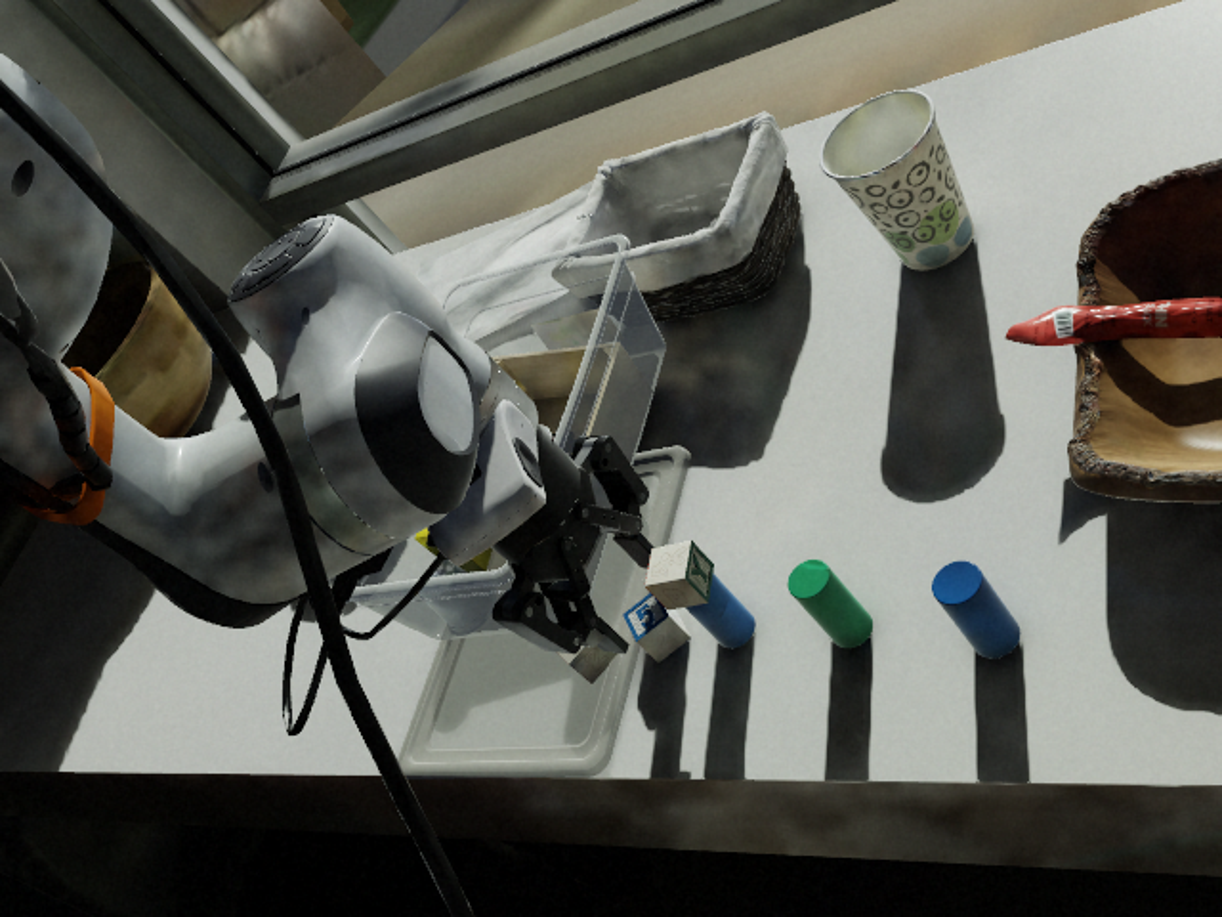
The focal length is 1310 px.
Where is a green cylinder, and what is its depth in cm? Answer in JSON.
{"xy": [846, 633], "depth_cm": 81.6}
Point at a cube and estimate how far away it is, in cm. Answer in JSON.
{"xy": [669, 566], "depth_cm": 83.1}
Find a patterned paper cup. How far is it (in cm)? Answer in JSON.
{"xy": [883, 180], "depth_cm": 92.5}
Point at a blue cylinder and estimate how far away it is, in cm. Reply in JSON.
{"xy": [953, 595], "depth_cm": 73.2}
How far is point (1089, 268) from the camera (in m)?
0.831
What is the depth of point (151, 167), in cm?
163.5
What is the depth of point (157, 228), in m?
1.629
